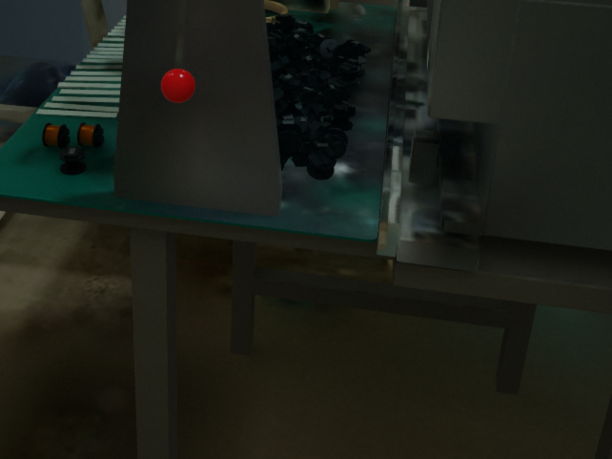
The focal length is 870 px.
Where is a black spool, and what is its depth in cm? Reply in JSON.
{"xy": [73, 161], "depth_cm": 94.5}
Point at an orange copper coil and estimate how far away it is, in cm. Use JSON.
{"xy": [49, 131], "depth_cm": 99.5}
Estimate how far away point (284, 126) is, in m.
0.97
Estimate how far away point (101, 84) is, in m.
1.17
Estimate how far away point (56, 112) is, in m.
1.09
